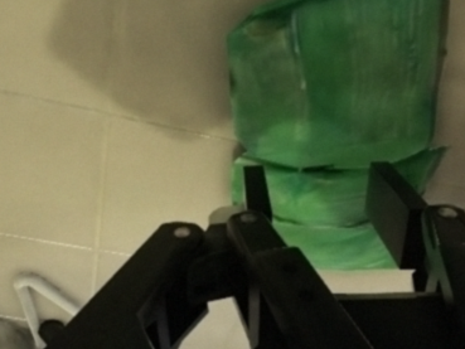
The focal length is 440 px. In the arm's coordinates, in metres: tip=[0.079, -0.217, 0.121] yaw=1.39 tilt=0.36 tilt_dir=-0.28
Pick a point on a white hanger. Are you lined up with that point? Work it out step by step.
White hanger: at (57, 299)
Going straight down, the gripper lands at: (308, 143)
Offset right in the image ≈ -0.156 m
Offset up in the image ≈ -0.151 m
Image right, in the arm's axes = (cos(yaw), sin(yaw)) = (cos(1.39), sin(1.39)) = (0.180, 0.984)
Image up, in the arm's axes = (-sin(yaw), cos(yaw)) = (-0.984, 0.180)
Move = offset right × image right + offset up × image up = -0.156 × (0.180, 0.984) + (-0.151) × (-0.984, 0.180) = (0.121, -0.181) m
Target = tip + move = (0.079, -0.217) + (0.121, -0.181) = (0.200, -0.398) m
Length of the move = √(0.121² + (-0.181)²) = 0.218 m
Lined up (within 0.02 m)? 0.218 ≥ 0.02, so no
